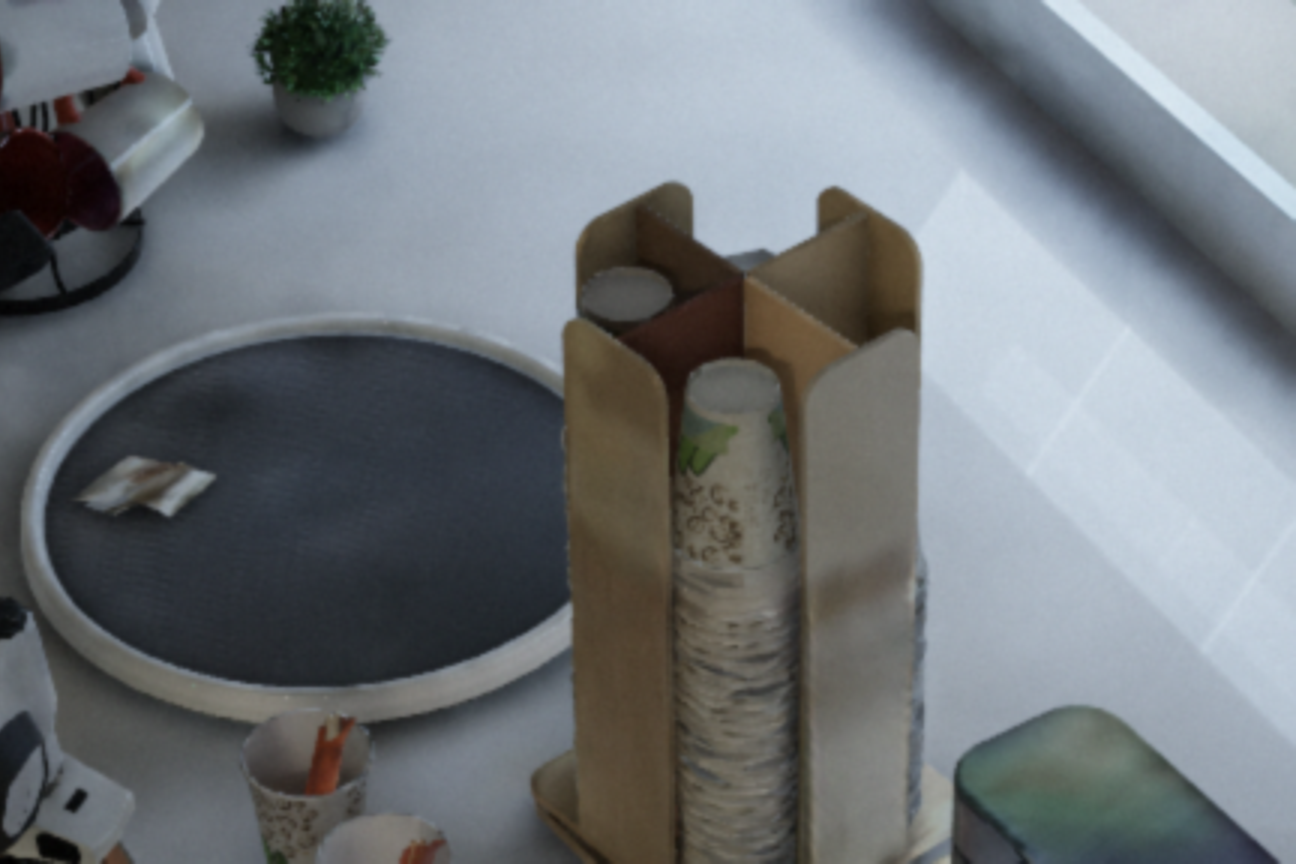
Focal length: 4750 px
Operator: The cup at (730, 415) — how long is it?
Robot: Looks like 0.4 feet.
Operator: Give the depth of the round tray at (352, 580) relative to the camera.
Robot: It's roughly 11.3 feet from the lens.
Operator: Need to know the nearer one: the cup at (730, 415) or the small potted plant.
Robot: The cup is the nearer one.
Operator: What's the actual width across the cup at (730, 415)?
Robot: About 0.2 feet.
